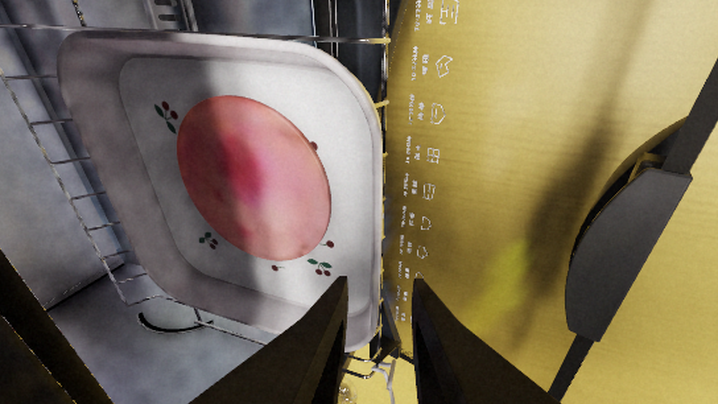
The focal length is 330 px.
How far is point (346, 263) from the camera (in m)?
0.163
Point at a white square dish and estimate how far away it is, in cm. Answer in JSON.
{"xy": [141, 112], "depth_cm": 15.7}
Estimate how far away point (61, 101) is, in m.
0.237
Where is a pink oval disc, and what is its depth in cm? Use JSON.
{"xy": [247, 147], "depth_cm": 14.3}
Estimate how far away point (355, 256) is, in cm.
15.9
